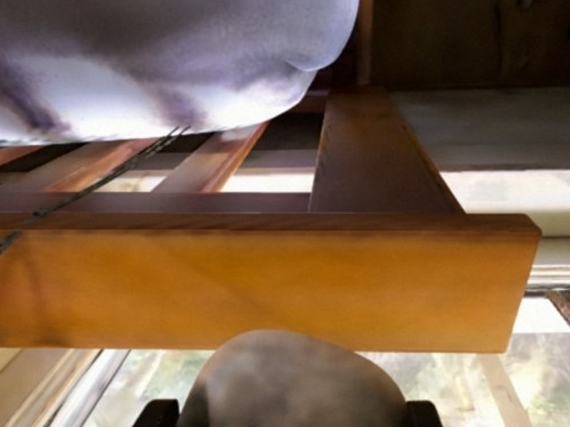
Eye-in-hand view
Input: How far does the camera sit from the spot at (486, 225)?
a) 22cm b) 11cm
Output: b) 11cm
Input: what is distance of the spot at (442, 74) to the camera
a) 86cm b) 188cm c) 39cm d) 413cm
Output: a) 86cm
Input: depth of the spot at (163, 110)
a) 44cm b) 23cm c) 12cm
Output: b) 23cm
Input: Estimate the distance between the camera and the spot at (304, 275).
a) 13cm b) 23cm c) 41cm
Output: a) 13cm
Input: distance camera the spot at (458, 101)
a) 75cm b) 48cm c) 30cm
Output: a) 75cm
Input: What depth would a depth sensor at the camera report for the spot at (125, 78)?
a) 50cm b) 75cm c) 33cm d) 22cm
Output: d) 22cm
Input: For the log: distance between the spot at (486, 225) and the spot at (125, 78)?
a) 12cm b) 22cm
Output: b) 22cm
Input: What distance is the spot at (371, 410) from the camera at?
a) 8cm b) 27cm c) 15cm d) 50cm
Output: a) 8cm
